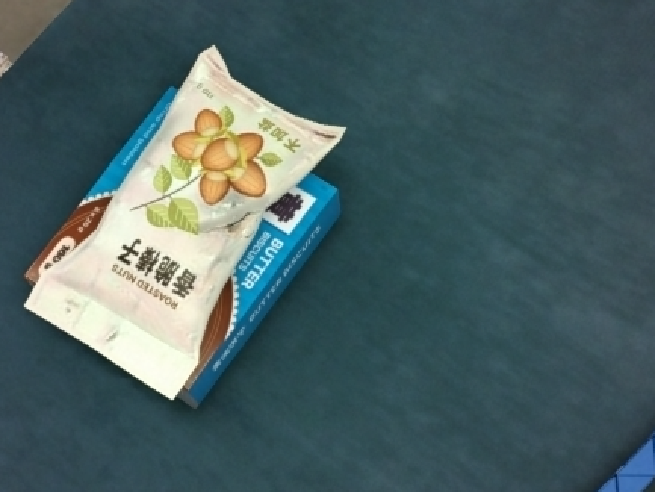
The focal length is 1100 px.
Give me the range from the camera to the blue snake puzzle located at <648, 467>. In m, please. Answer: 0.663
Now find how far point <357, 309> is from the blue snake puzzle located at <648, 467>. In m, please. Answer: 0.206
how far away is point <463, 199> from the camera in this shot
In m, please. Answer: 0.757
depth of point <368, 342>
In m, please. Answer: 0.725
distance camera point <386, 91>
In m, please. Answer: 0.789
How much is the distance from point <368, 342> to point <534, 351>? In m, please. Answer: 0.108
